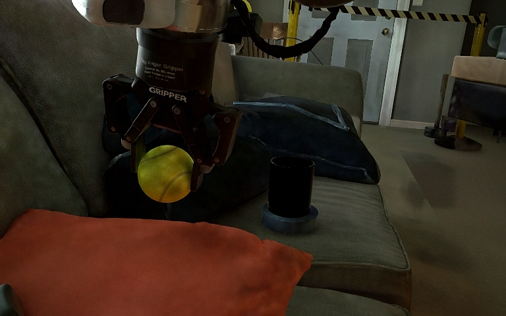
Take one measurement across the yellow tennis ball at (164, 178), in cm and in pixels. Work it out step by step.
Physical size: about 6.3 cm
Edge pixels: (162, 202), (167, 145)
Size in the image = sqrt((167 - 162)^2 + (202 - 145)^2) = 57 px
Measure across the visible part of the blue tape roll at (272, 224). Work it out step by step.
Physical size: about 10.6 cm
Edge pixels: (261, 217), (317, 220)
Size in the image = sqrt((317 - 261)^2 + (220 - 217)^2) = 56 px
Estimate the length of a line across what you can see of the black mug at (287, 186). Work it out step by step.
Physical size: about 8.0 cm
Edge pixels: (268, 185), (312, 189)
Size in the image = sqrt((312 - 268)^2 + (189 - 185)^2) = 44 px
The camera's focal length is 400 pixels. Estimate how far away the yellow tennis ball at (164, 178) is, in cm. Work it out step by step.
Depth = focal length * physical size / size in the image = 400 * 6.3 / 57 = 44.2 cm
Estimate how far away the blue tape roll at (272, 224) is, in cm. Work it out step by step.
Depth = focal length * physical size / size in the image = 400 * 10.6 / 56 = 75.7 cm
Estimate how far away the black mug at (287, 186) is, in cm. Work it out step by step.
Depth = focal length * physical size / size in the image = 400 * 8.0 / 44 = 72.7 cm
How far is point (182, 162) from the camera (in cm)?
43.3
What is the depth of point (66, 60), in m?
0.722
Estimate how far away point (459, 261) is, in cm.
151.9
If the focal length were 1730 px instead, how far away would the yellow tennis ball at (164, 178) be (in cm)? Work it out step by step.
Depth = focal length * physical size / size in the image = 1730 * 6.3 / 57 = 191.2 cm
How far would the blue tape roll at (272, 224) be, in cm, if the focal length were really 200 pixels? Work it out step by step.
Depth = focal length * physical size / size in the image = 200 * 10.6 / 56 = 37.9 cm
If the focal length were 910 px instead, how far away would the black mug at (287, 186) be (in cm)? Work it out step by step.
Depth = focal length * physical size / size in the image = 910 * 8.0 / 44 = 165.5 cm
